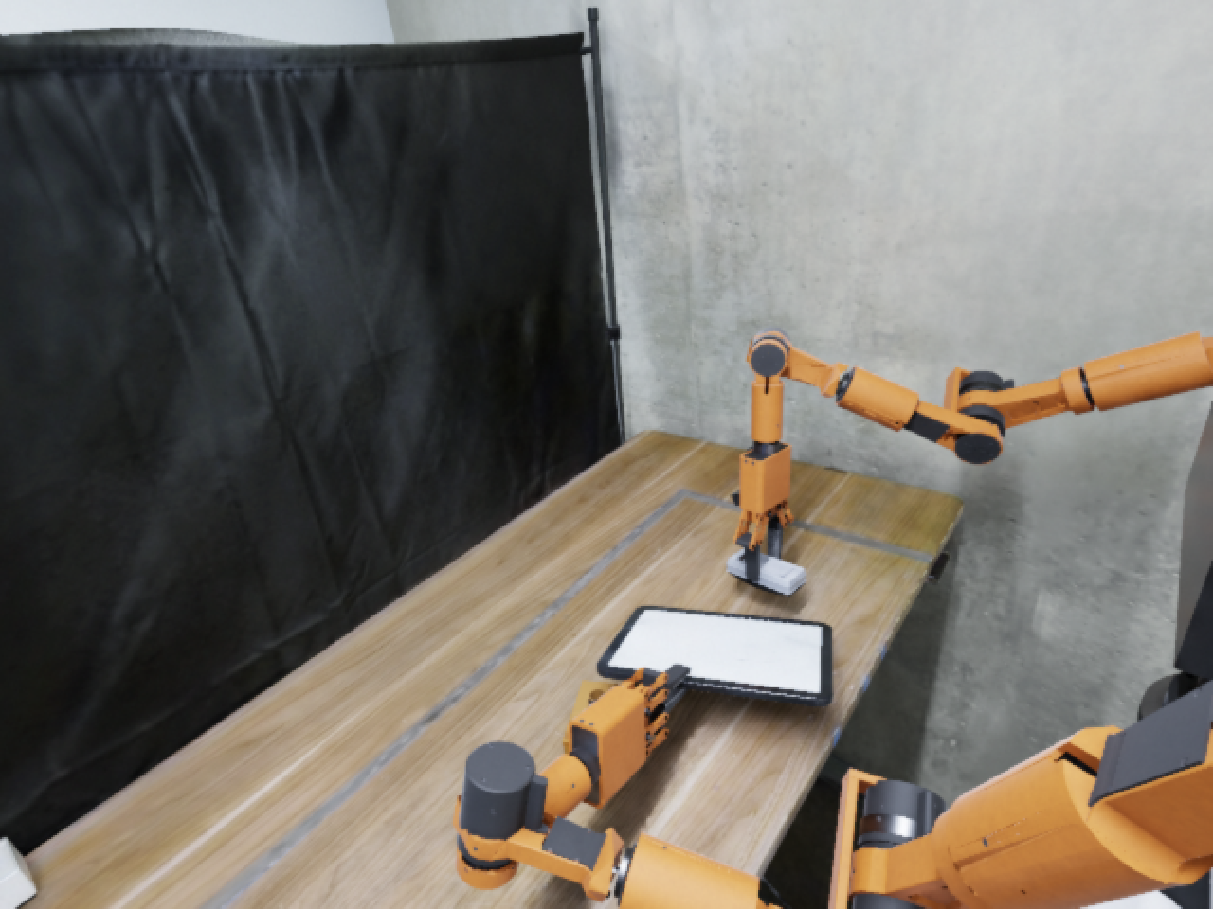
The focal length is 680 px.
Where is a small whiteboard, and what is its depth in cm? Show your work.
Pixel: (798, 661)
Edge pixels: (610, 643), (831, 665)
Size in pixels = sqrt((831 - 610)^2 + (665 - 643)^2) = 222 px
Real size: about 27.8 cm
Depth = focal length * real size / size in pixels = 680 * 27.8 / 222 = 85.2 cm
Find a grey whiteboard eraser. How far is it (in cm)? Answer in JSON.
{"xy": [770, 570], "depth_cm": 101.1}
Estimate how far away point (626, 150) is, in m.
1.41
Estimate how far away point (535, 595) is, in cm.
115.6
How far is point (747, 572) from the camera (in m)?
1.02
